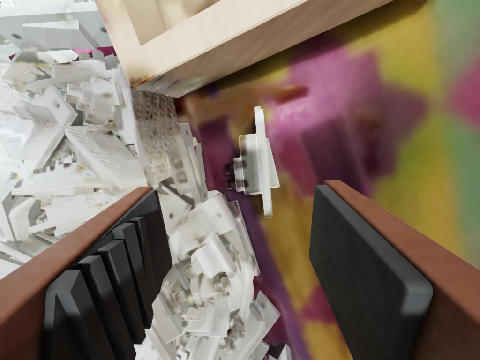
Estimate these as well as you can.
- Alignment to the white switch at (258, 160), two components please: lateral and vertical.
- 0.9 cm to the right / 0.8 cm up.
- How far ahead, along the approach direction, is the white switch at (258, 160) from the gripper fingers?
- 4.8 cm.
- On which side, left or right, of the fingers is the spot at pixel (52, 214)?
- Left.
- How does the arm need to move the fingertips, in the gripper frame, to reach the spot at pixel (6, 12)?
- 10.8 cm to the left / 7.5 cm up / 6.0 cm forward.
- Report the spot at pixel (265, 153)'s offset above or below the gripper's aim line in the end effector's frame.
- 1.2 cm up.
- Relative to the hand, does the spot at pixel (265, 153) fall on the left or right?
- Right.
- The spot at pixel (52, 214): how far in front of the fingers, along the direction the hand points?
- 6.1 cm.
